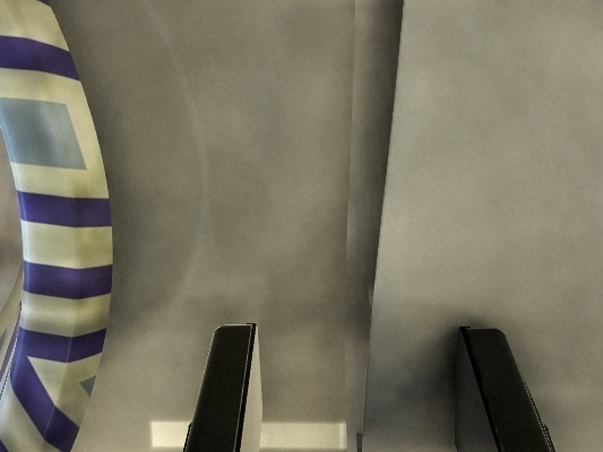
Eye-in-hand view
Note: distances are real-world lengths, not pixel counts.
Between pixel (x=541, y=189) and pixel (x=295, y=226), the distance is 4.7 cm.
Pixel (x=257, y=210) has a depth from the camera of 11.7 cm.
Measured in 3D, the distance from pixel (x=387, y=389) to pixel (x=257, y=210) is 4.3 cm.
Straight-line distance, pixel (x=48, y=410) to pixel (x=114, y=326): 3.8 cm.
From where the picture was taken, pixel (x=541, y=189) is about 9.8 cm away.
